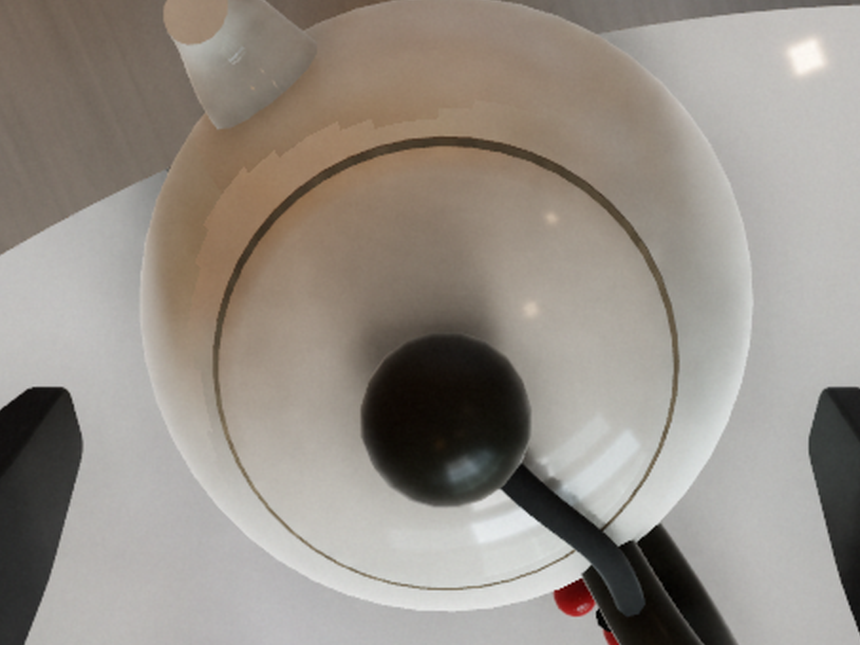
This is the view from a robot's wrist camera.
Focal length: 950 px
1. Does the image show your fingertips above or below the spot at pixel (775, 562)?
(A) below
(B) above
B
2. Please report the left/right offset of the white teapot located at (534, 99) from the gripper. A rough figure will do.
1 cm right
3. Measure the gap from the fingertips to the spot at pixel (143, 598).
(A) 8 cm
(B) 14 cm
A
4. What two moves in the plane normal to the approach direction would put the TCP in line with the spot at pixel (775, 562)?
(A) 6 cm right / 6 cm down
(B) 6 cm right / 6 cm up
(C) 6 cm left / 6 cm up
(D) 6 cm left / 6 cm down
A
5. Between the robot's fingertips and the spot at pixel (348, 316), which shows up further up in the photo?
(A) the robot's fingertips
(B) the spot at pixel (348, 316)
B
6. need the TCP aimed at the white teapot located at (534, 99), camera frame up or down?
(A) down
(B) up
B
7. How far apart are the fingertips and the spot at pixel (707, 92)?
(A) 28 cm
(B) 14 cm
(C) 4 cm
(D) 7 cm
D
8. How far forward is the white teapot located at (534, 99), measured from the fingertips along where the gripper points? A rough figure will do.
1 cm
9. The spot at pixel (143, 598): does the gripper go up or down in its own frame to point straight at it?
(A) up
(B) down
B
